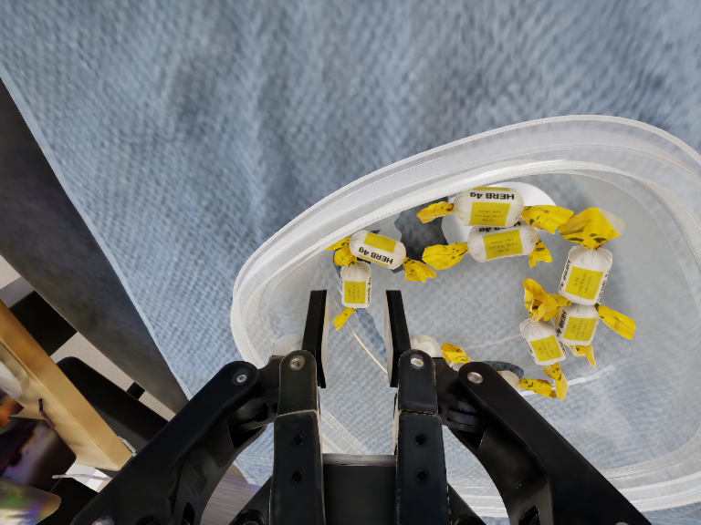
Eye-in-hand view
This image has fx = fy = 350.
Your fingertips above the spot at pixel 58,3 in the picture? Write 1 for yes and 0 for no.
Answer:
0.
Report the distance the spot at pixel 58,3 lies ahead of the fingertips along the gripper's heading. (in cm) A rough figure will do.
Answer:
About 5 cm along the axis.
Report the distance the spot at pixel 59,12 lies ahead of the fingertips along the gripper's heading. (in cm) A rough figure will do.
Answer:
About 5 cm along the axis.
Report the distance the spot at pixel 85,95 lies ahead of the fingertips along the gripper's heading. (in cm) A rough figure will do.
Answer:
About 5 cm along the axis.
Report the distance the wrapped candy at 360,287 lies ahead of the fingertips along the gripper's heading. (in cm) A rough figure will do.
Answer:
About 1 cm along the axis.
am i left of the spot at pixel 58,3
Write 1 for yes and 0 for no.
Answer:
0
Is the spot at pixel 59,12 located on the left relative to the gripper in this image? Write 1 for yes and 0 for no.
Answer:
1
